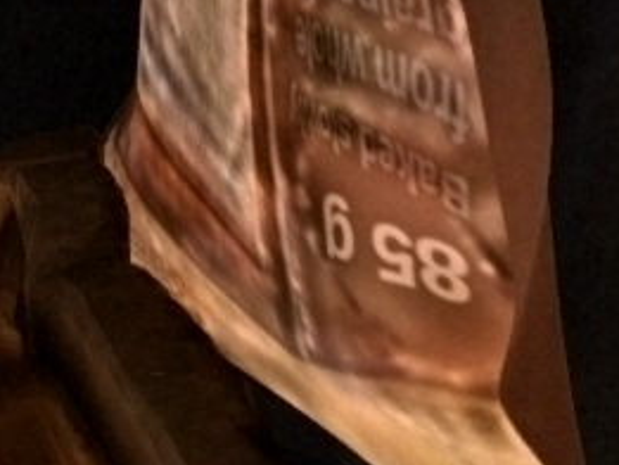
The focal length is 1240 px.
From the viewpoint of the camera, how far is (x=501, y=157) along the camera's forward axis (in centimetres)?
19.3

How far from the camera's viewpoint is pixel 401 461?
0.853 ft

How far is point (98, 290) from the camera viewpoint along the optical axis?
0.10m

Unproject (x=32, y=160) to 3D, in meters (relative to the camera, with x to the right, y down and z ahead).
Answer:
(-0.031, -0.008, 0.138)

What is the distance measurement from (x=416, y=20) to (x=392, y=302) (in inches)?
2.24

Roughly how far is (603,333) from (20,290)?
0.772 ft

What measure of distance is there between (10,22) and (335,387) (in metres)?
0.15

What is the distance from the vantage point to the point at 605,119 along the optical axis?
0.28 metres

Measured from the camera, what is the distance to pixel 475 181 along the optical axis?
0.19m

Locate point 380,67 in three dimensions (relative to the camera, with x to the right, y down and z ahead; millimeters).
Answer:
(11, -25, 190)

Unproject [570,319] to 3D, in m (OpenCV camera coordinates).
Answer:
(0.068, 0.022, 0.328)

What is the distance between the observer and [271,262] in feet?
0.79

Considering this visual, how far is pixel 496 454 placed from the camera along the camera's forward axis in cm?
23.0

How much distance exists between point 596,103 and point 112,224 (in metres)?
0.18

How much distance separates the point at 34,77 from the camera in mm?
343

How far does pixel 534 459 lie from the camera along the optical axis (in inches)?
8.88

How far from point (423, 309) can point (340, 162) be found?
31 mm
